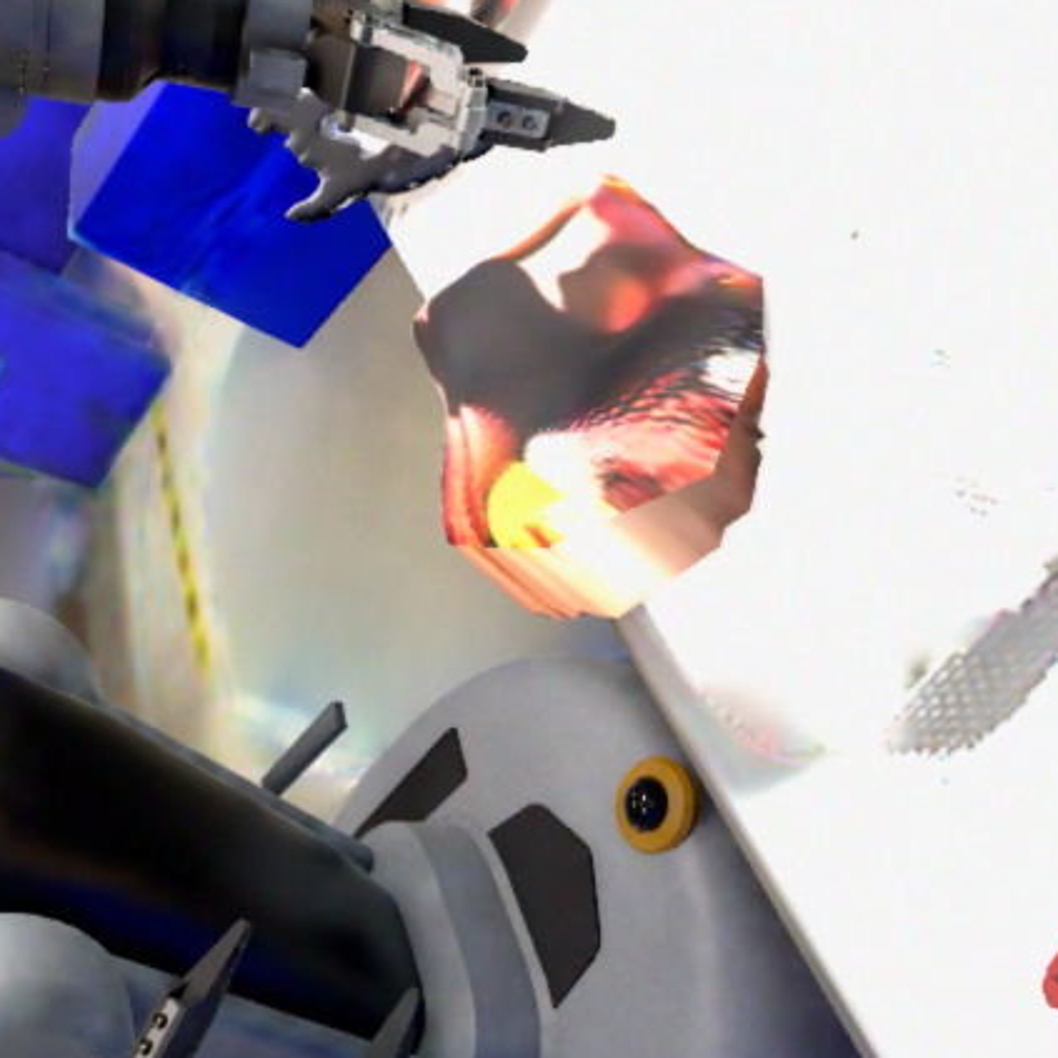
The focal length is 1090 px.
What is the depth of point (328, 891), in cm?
74.7
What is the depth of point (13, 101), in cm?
38.1
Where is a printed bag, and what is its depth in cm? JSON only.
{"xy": [559, 406], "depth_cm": 55.2}
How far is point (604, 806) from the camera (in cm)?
84.0
